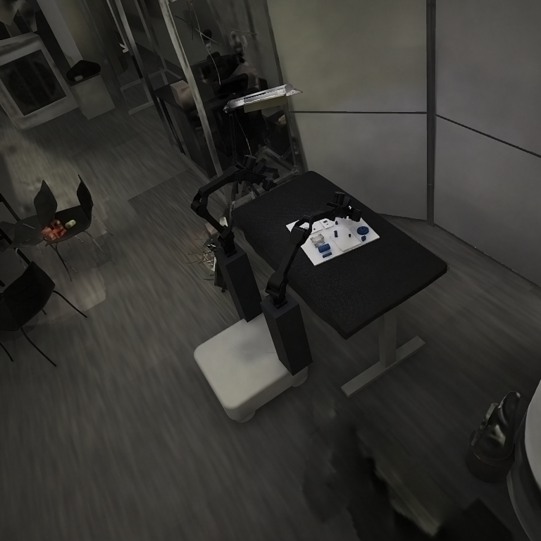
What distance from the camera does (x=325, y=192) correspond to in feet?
8.74

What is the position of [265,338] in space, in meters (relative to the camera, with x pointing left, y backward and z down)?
(0.028, -2.635, 0.412)

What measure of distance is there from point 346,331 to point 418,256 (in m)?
0.56

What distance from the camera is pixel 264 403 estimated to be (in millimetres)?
2495

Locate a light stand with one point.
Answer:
(275, 94)

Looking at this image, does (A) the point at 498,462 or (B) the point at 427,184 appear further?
(B) the point at 427,184

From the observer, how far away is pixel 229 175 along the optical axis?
2150 mm

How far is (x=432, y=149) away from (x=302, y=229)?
4.471ft

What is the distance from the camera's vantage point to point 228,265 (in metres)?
2.40

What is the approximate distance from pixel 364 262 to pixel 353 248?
113 millimetres

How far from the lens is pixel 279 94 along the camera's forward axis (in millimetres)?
1916

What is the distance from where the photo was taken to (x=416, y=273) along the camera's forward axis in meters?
2.08

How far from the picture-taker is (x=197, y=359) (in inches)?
103.59

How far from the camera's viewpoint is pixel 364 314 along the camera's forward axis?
1.97 metres

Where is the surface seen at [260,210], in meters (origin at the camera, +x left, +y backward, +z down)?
(0.063, -2.667, -0.365)

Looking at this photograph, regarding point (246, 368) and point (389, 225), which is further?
point (246, 368)

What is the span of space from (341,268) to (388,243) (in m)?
0.29

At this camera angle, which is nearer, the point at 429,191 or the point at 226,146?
the point at 429,191
